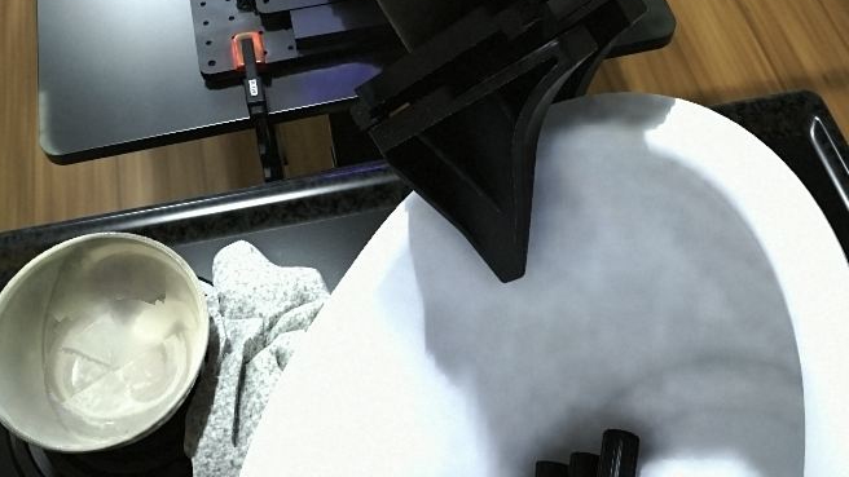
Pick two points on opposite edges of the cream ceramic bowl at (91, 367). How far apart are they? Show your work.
Physical span ≈ 15.6 cm
Edge pixels: (93, 233), (93, 452)
Span in pixels = 452 - 233 = 219 px
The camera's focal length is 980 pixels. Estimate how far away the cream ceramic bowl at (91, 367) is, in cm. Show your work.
Distance from the camera = focal length × physical span / span in pixels = 980 × 15.6 / 219 = 69.8 cm
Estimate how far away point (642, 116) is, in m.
0.332
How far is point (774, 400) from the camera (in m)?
0.384
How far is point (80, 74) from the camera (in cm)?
96.5
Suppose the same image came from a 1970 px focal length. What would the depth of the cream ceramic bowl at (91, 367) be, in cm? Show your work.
Distance from the camera = focal length × physical span / span in pixels = 1970 × 15.6 / 219 = 140.3 cm
